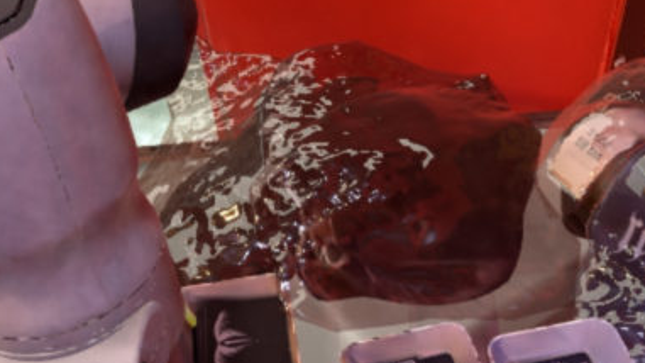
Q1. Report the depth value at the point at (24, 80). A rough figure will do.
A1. It's 23 cm away.

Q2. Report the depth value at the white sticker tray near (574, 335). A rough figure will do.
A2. It's 50 cm away.

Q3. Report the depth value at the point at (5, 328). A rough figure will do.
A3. It's 28 cm away.

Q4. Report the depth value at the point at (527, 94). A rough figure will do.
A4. It's 104 cm away.

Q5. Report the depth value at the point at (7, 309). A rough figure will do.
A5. It's 27 cm away.

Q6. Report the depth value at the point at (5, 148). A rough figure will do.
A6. It's 23 cm away.

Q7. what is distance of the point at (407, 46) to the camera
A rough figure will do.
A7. Depth: 96 cm.

